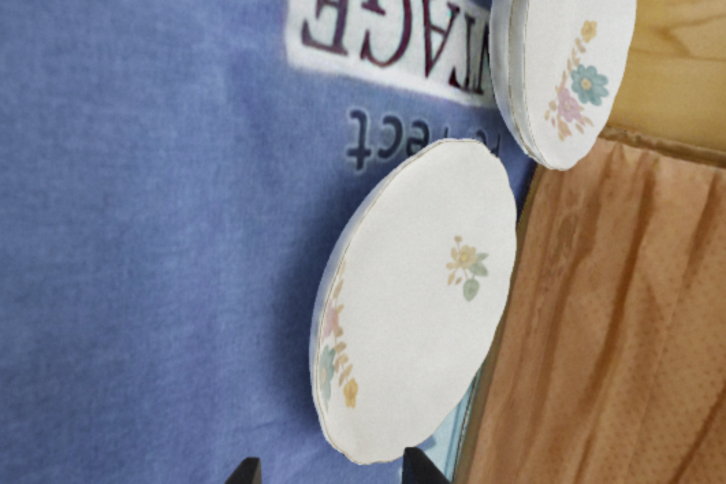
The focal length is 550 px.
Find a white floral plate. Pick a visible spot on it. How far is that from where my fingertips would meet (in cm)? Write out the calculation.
Where the fingertips would meet: pixel (331, 478), depth ≈ 10.7 cm
White floral plate: pixel (386, 379), depth ≈ 20.3 cm
Forward = object depth - fingertip depth = 20.3 - 10.7 = 9.6 cm
Right of the fingertips ≈ 2.0 cm
Down from the fingertips ≈ 0.6 cm
Distance = sqrt(forward^2 + right^2 + down^2) = sqrt(9.6^2 + 2.0^2 + 0.6^2) = 9.8 cm
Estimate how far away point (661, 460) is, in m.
0.315
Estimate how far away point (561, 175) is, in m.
0.281
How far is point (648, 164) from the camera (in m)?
0.308
